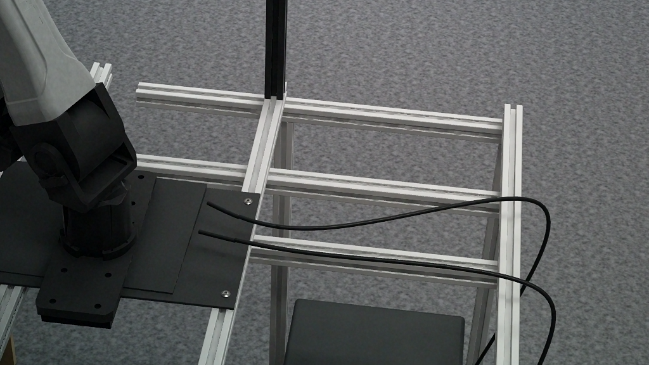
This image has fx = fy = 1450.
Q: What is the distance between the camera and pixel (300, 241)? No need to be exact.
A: Somewhere near 1.4 meters.
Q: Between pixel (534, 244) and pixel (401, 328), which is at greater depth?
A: Pixel (534, 244), I'd say.
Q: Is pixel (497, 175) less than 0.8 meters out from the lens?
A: no
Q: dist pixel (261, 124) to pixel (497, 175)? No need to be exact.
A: The distance is about 0.3 meters.
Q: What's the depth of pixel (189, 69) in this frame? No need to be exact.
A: It's about 2.7 meters away.
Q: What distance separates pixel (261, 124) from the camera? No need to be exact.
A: Roughly 1.5 meters from the viewpoint.
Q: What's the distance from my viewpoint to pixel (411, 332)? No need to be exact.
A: It's roughly 1.7 meters from the lens.
